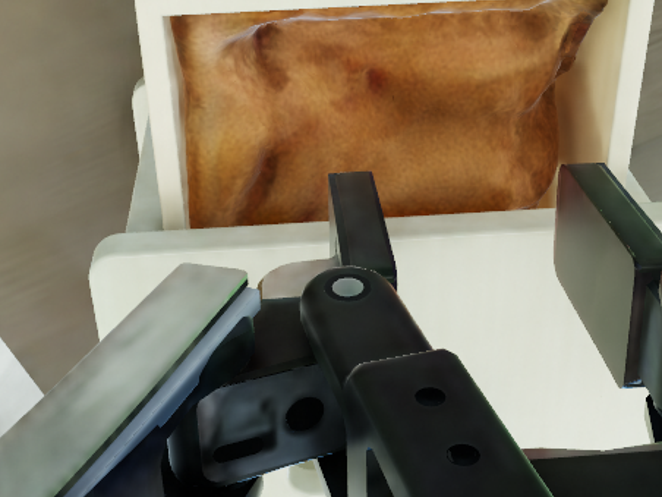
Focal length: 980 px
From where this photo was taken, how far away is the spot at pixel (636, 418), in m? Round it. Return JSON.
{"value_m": 0.26}
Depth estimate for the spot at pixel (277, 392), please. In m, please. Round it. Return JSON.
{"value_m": 0.12}
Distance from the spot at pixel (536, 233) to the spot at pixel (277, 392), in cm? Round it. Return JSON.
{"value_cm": 12}
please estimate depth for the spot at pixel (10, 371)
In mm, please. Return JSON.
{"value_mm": 1294}
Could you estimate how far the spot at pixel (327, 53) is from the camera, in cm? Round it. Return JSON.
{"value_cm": 24}
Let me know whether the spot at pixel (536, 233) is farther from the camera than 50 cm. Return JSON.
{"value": false}
